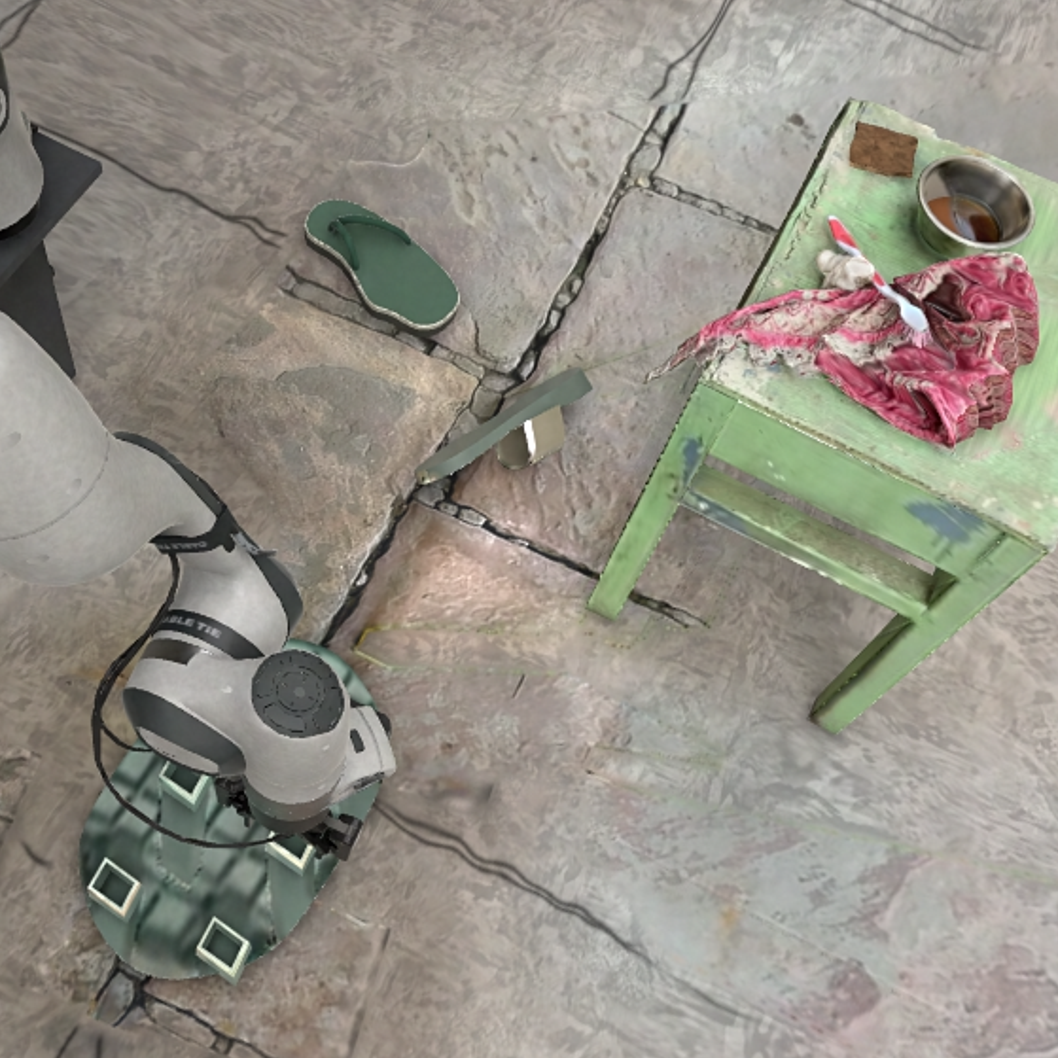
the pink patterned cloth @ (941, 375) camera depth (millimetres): 1001
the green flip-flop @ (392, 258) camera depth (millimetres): 1564
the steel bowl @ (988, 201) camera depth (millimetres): 1124
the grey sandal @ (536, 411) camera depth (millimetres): 1436
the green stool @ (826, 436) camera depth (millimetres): 1018
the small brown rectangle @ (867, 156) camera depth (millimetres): 1142
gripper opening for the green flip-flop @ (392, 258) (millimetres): 106
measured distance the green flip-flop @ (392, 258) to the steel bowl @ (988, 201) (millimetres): 724
